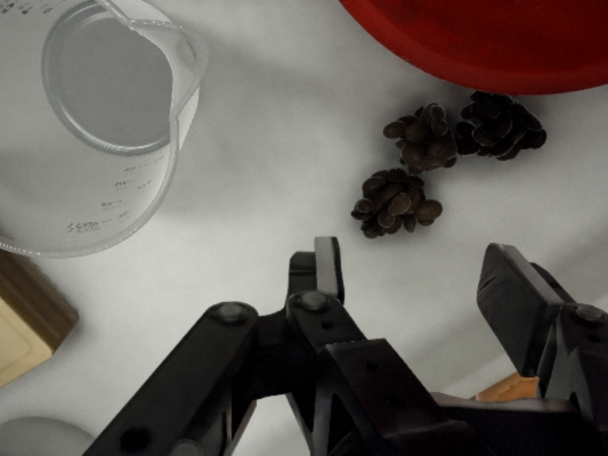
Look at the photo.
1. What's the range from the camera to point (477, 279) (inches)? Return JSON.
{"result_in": 10.5}
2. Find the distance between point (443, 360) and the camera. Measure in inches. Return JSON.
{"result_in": 10.6}
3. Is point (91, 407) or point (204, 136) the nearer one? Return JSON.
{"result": "point (204, 136)"}
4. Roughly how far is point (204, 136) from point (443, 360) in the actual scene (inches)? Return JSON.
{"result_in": 6.2}
